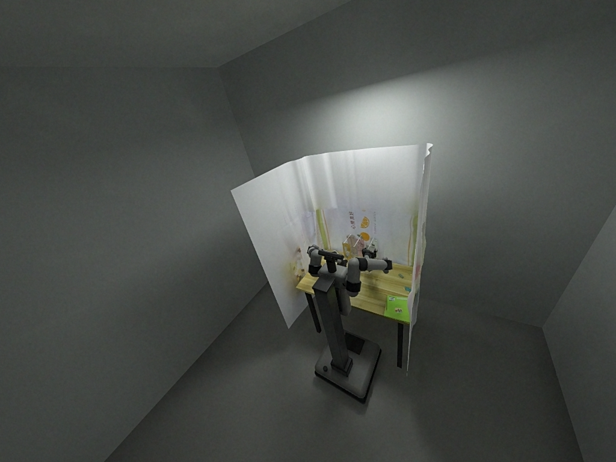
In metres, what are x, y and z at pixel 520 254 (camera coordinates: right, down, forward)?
(1.755, 0.197, 1.720)

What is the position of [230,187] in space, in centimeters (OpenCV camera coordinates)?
(-94.3, -52.8, 251.6)

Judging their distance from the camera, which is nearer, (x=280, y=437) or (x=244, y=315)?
(x=280, y=437)

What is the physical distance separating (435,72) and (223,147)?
207.7 cm

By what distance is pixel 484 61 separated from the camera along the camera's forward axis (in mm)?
1263

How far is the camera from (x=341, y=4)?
1.44 metres

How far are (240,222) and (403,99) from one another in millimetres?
2149

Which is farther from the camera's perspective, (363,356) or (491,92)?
(363,356)

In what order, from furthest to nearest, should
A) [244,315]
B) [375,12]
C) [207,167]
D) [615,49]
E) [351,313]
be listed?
[244,315]
[351,313]
[207,167]
[375,12]
[615,49]

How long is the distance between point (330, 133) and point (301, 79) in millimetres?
517

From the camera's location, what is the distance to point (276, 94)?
6.705ft

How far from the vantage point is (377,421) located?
1634 mm

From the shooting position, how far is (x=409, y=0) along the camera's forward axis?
4.212 ft

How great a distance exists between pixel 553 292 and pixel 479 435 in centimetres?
129.3

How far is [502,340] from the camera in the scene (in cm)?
193.2

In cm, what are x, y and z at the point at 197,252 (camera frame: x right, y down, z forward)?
(-120.3, 23.3, 226.7)

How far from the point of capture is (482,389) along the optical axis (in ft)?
5.47

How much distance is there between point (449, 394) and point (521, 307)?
1.09 metres

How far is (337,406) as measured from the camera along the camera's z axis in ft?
5.81

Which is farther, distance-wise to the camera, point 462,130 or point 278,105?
point 278,105

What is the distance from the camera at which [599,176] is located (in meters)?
1.28

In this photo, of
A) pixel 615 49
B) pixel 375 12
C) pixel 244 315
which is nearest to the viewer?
pixel 615 49

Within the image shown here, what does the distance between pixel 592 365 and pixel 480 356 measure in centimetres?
65.7
